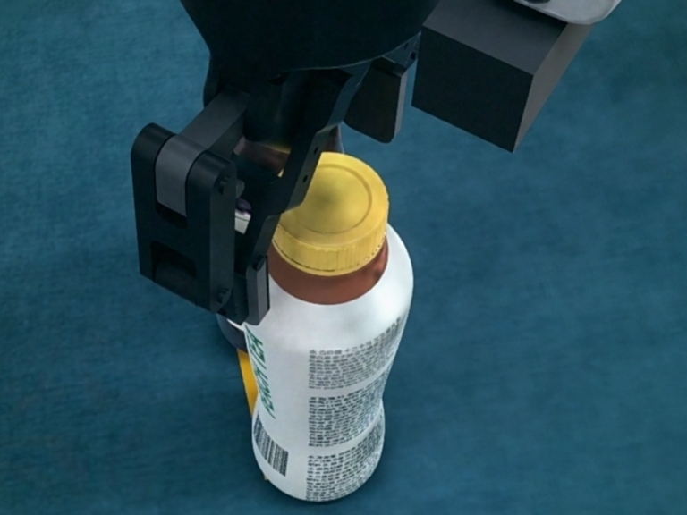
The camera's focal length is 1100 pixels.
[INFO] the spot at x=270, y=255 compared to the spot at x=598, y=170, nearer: The spot at x=270, y=255
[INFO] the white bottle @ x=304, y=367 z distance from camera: 41 cm
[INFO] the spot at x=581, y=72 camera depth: 70 cm
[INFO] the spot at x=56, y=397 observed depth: 57 cm
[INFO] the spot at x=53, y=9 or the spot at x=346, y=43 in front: The spot at x=346, y=43
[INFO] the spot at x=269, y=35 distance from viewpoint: 26 cm
